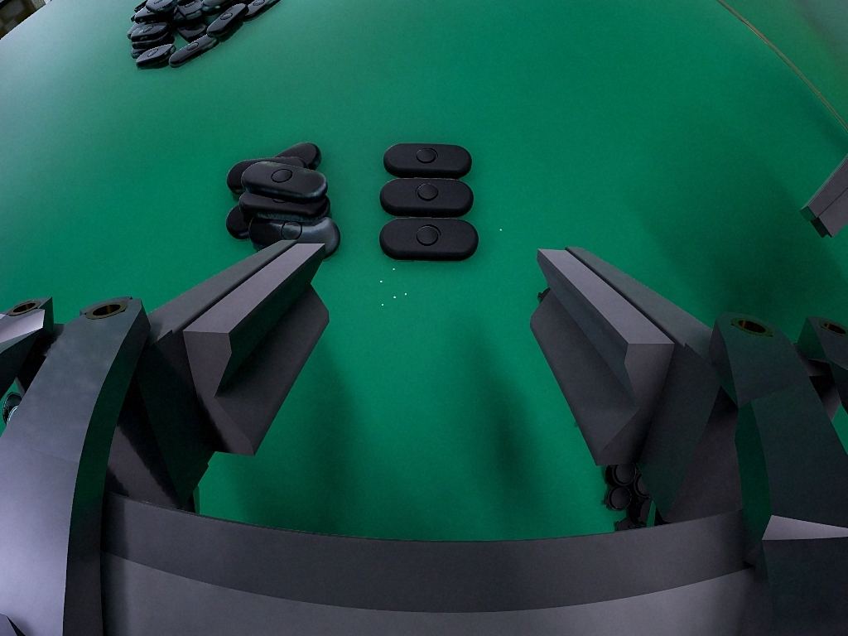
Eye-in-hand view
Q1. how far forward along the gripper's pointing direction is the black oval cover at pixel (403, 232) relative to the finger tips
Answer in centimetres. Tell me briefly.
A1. I'd say 8.5cm.

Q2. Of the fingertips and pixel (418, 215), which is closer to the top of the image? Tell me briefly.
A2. Pixel (418, 215) is nearer the top of the image than the fingertips.

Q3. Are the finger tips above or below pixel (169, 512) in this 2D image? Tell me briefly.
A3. In the 2D image, the finger tips are above pixel (169, 512).

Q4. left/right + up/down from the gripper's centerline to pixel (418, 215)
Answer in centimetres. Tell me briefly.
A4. 0.7cm left and 0.3cm up to line up with pixel (418, 215).

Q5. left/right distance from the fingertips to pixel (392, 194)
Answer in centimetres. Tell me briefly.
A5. Close to 1.9cm left.

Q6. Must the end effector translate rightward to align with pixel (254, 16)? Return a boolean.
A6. False

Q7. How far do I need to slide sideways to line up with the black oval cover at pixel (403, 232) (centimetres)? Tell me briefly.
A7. From here, 1.3cm left.

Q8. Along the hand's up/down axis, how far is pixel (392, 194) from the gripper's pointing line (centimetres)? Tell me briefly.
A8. Move 1.3cm up.

